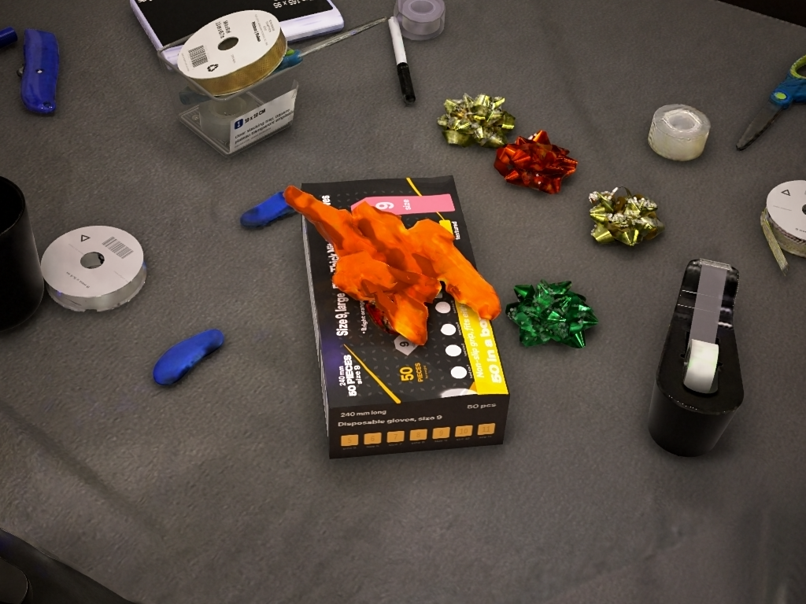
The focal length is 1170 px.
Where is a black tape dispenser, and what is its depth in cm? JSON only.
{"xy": [703, 288], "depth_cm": 91.8}
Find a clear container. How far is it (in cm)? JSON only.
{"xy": [274, 108], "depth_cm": 108.1}
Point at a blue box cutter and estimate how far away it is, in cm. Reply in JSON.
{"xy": [31, 93], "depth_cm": 112.0}
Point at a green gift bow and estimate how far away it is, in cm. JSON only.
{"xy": [539, 313], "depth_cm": 94.4}
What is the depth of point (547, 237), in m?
1.04
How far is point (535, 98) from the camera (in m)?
1.17
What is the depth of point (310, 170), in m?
1.08
